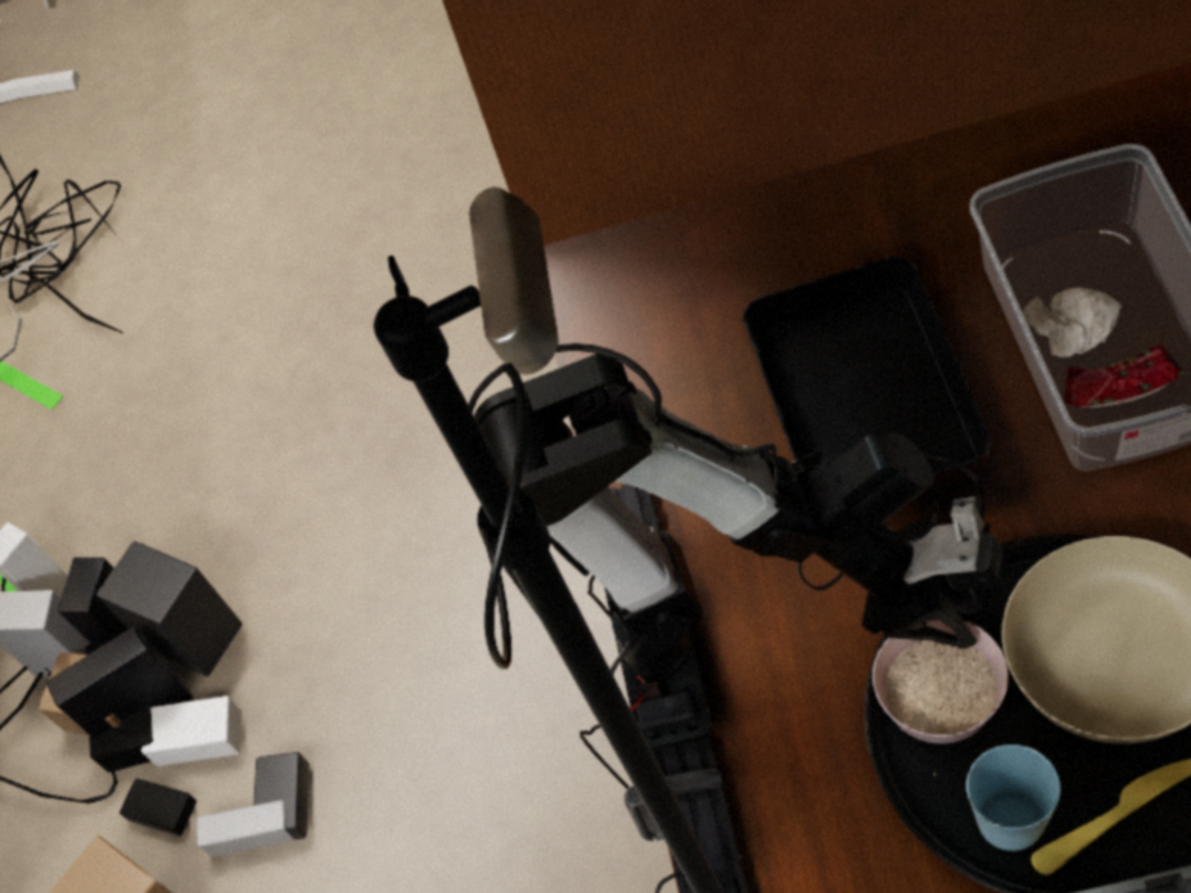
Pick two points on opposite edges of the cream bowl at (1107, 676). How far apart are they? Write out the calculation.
Real span ≈ 19.3 cm
Opposite edges: (1121, 536), (1121, 742)
Span in pixels = 742 − 536 = 206 px
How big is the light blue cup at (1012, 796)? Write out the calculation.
Real span ≈ 7.6 cm
Opposite edges: (967, 774), (1051, 816)
Span in pixels = √((1051 − 967)² + (816 − 774)²) = 94 px
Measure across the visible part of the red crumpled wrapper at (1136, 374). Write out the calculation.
Real span ≈ 11.0 cm
Opposite edges: (1064, 393), (1177, 364)
Span in pixels = √((1177 − 1064)² + (393 − 364)²) = 117 px
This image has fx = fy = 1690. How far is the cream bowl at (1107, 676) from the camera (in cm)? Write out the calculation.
Distance from the camera = focal length × real span ÷ span in pixels = 1690 × 19.3 ÷ 206 = 158.3 cm
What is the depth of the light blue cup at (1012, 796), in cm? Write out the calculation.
Distance from the camera = focal length × real span ÷ span in pixels = 1690 × 7.6 ÷ 94 = 136.6 cm
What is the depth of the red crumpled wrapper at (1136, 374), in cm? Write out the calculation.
Distance from the camera = focal length × real span ÷ span in pixels = 1690 × 11.0 ÷ 117 = 158.9 cm
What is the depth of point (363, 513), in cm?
270.6
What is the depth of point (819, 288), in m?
1.770
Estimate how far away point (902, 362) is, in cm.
174.3
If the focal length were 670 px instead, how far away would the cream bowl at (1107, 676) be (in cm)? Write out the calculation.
Distance from the camera = focal length × real span ÷ span in pixels = 670 × 19.3 ÷ 206 = 62.8 cm
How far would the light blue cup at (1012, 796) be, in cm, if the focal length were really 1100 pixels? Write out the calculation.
Distance from the camera = focal length × real span ÷ span in pixels = 1100 × 7.6 ÷ 94 = 88.9 cm
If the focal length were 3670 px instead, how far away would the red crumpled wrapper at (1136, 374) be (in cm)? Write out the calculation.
Distance from the camera = focal length × real span ÷ span in pixels = 3670 × 11.0 ÷ 117 = 345.0 cm
